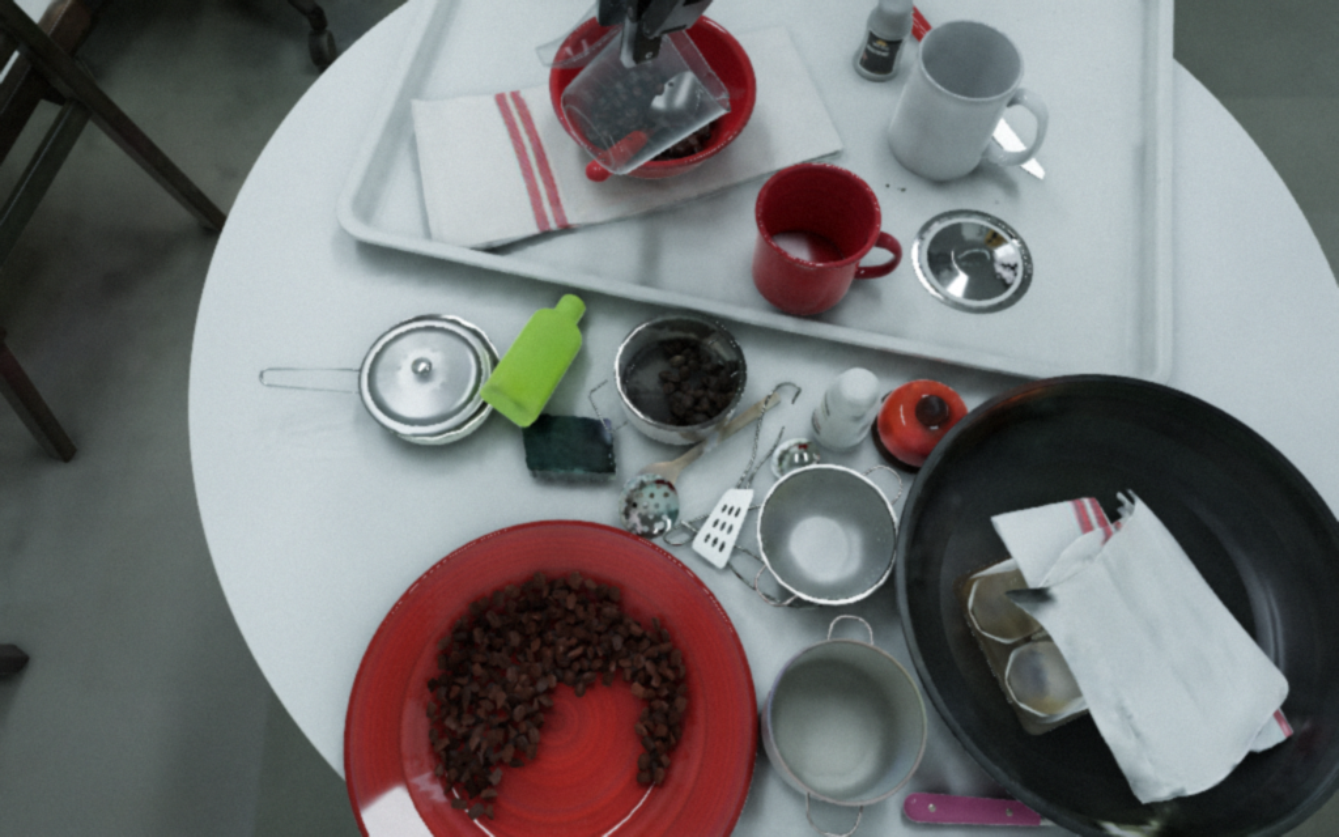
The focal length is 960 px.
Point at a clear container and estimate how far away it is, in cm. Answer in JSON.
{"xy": [644, 105], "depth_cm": 57.3}
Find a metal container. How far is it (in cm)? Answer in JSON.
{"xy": [824, 697], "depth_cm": 64.1}
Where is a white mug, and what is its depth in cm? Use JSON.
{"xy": [970, 92], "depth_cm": 80.0}
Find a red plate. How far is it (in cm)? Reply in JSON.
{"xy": [572, 776], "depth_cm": 61.3}
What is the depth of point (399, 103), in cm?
78.5
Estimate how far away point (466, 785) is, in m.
0.61
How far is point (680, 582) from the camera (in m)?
0.64
